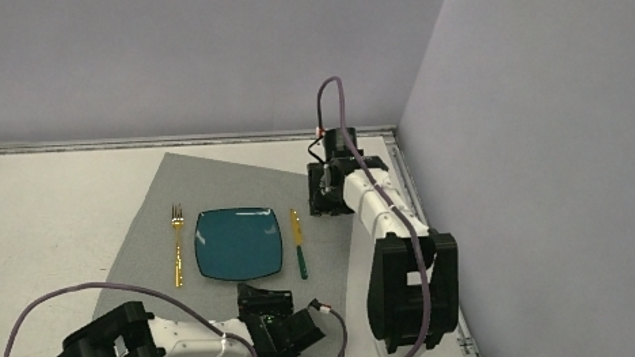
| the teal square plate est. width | 19.1 cm |
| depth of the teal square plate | 107.6 cm |
